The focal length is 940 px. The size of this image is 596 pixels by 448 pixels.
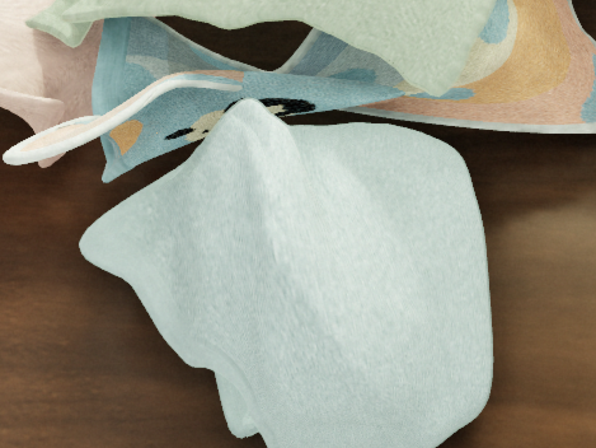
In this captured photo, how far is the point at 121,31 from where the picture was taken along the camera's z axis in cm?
30.8

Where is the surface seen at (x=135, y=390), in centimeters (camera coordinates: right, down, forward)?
(-4.8, 4.9, 28.3)

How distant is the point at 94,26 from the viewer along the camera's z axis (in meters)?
0.342

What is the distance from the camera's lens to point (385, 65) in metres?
0.274

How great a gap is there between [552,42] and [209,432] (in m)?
0.161

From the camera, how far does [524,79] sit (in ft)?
0.948

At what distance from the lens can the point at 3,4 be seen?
12.88 inches

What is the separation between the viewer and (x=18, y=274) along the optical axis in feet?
1.018

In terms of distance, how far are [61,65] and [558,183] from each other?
0.566 feet

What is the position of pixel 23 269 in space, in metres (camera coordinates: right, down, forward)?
(-0.090, 0.015, 0.311)

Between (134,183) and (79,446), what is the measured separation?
0.093m

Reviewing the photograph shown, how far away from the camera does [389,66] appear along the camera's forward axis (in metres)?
0.273

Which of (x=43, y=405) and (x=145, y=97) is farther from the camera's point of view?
(x=43, y=405)

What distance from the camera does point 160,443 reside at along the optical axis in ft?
0.896

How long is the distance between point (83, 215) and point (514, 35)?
15.3cm

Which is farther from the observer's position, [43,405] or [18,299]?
[18,299]
